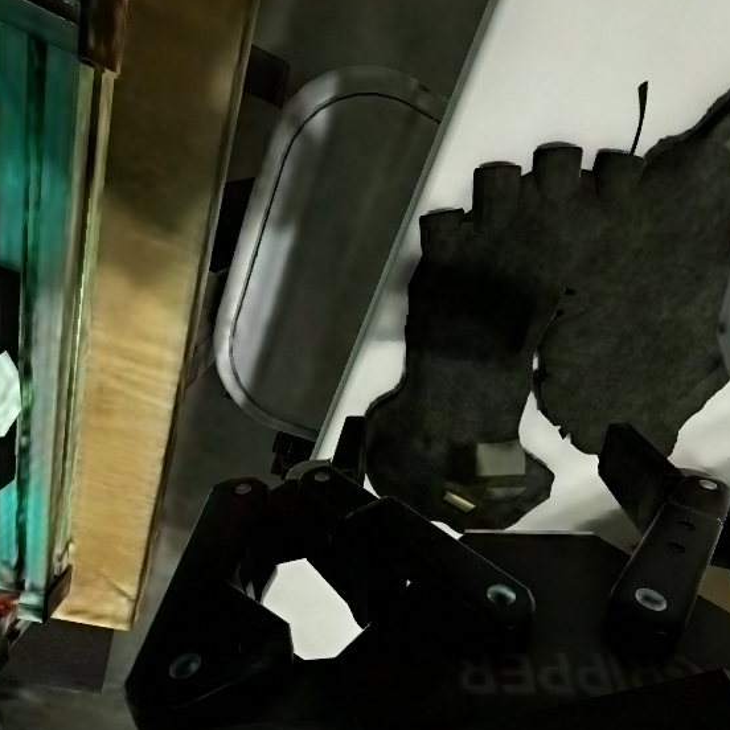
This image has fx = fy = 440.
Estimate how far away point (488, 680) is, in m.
0.068
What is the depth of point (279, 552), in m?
0.113
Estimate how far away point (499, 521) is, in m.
0.273
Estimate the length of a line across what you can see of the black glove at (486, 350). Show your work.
Actual size ≈ 19.4 cm
Edge pixels: (436, 522), (545, 148)
Size in the image = √((545 - 436)² + (522 - 148)²) = 390 px
